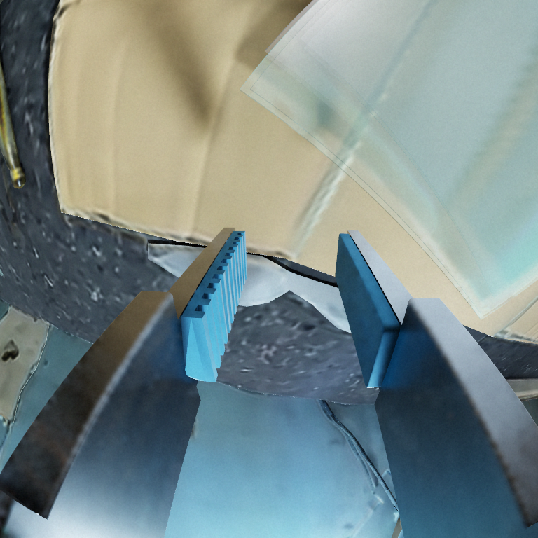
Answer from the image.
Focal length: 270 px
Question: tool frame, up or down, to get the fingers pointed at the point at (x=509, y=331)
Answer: down

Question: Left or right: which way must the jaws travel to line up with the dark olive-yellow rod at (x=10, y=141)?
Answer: left

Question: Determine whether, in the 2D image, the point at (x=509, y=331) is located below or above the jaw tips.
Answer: below

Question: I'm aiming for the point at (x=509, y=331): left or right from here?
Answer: right

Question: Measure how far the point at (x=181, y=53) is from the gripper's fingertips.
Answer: 8.9 cm

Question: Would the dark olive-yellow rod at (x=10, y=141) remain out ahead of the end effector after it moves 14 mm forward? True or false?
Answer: true

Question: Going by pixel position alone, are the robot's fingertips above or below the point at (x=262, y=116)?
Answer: below

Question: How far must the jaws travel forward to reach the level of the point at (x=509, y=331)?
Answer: 6.9 cm

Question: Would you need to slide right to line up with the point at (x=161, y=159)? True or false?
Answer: false

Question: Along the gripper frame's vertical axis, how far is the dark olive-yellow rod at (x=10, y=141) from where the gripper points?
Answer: 6.4 cm up

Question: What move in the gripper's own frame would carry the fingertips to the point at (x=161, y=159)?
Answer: 5.8 cm left, then 3.2 cm up, then 3.3 cm forward

